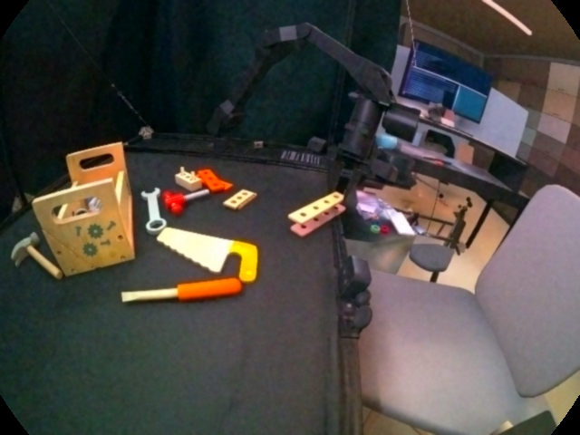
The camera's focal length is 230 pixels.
The depth at the toy vise screw at (170, 204) is 40.1 centimetres.
The camera's distance to the wooden block at (185, 182) comes out to 48.2 centimetres.
distance from the screwdriver at (224, 289) to the hammer at (26, 249) is roughly 39.0 centimetres
The camera sees the hammer at (26, 249) at a depth of 22.0 centimetres.
Out of the surface at (200, 378) and the saw at (186, 242), the one further from the camera is the saw at (186, 242).
Between the surface at (223, 166) and the long wooden strip at (309, 210), the lens is nearest to the long wooden strip at (309, 210).
